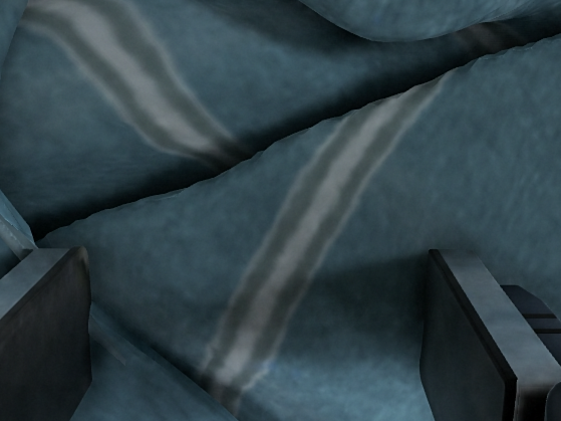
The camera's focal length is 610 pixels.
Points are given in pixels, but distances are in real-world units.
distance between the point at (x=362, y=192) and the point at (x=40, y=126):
49 mm
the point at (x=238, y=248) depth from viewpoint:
88 mm
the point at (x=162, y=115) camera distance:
92 mm
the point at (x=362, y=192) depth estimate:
85 mm
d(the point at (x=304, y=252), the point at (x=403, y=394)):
33 mm
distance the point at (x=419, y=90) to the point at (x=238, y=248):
34 mm
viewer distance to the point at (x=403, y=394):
101 mm
